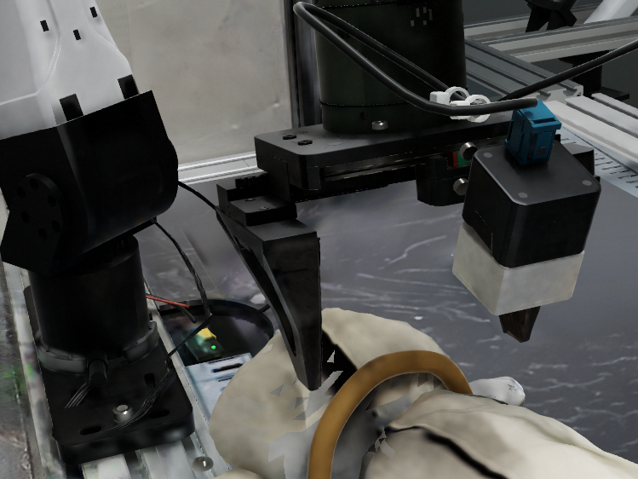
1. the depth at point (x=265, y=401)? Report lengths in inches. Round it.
18
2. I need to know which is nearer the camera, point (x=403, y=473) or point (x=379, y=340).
point (x=403, y=473)
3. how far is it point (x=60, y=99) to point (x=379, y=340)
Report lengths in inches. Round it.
8
